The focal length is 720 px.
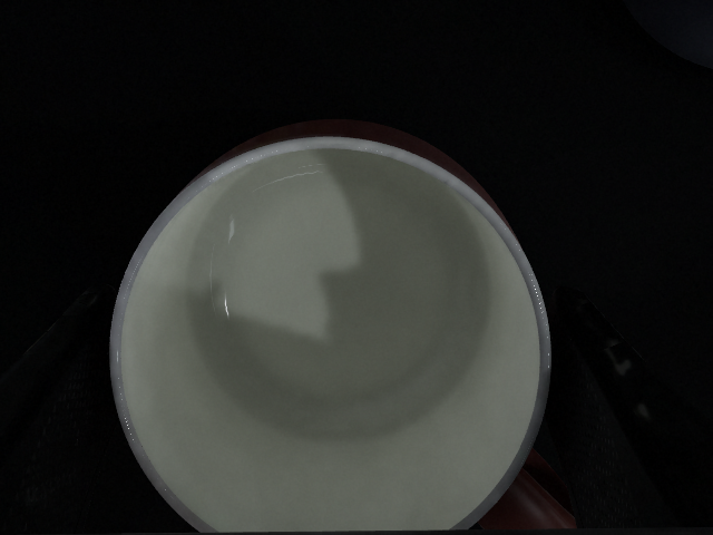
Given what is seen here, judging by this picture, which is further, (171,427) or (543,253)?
(543,253)

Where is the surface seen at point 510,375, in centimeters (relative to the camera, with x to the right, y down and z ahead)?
(3.5, 2.5, 16.4)

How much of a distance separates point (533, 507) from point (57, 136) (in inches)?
7.14

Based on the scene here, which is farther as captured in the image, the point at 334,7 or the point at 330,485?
the point at 334,7

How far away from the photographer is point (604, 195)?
232 mm

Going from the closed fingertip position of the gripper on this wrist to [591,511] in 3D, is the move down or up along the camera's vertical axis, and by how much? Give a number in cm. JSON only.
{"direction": "down", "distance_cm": 3.1}

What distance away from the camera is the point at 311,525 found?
15.2cm

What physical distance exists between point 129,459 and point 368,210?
12.0 cm

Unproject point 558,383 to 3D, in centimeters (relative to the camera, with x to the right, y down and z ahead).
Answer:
(3.9, 2.2, 13.8)

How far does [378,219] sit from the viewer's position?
20.6cm

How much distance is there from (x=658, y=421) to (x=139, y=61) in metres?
0.188

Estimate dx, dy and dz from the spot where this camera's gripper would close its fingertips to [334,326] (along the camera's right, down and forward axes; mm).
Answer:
(-2, 6, 61)

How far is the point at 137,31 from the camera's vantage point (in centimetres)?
22.7

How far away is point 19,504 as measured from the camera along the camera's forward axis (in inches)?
4.16

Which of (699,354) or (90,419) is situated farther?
(699,354)

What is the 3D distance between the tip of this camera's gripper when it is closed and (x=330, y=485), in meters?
0.052

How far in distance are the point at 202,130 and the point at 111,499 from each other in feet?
0.422

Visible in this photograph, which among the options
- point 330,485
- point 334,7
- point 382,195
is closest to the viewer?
point 330,485

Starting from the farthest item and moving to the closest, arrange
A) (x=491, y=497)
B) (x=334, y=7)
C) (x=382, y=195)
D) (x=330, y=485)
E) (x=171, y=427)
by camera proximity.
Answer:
(x=334, y=7) > (x=382, y=195) > (x=330, y=485) > (x=171, y=427) > (x=491, y=497)

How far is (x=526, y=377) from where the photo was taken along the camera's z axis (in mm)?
144

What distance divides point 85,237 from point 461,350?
0.127 metres

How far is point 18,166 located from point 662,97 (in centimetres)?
20.8

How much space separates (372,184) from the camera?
0.205 m

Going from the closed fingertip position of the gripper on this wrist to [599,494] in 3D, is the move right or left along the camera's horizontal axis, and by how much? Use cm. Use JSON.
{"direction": "right", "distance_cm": 4.5}

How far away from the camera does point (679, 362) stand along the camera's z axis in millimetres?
238

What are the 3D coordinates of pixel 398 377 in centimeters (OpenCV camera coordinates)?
(1.2, 3.2, 21.2)

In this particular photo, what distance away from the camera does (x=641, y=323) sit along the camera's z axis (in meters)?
0.237
